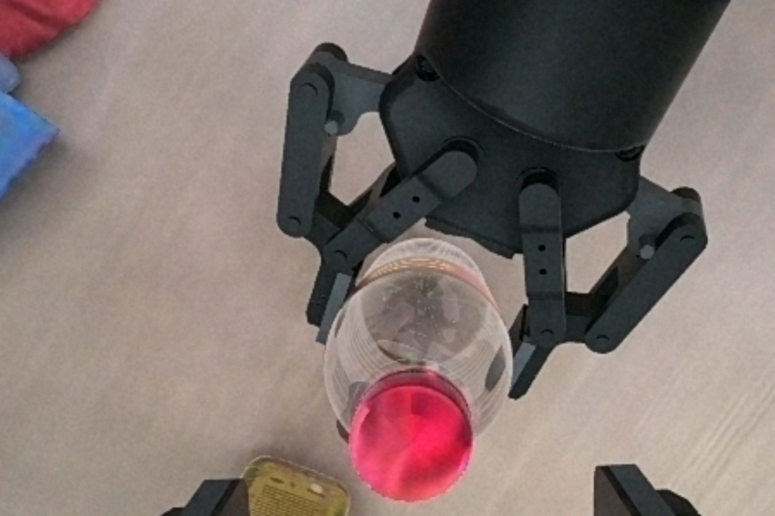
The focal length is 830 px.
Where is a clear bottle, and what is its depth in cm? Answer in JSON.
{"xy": [451, 299], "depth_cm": 25.2}
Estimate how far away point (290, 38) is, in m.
0.41
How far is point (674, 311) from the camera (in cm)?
44.2
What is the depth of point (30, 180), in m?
0.42
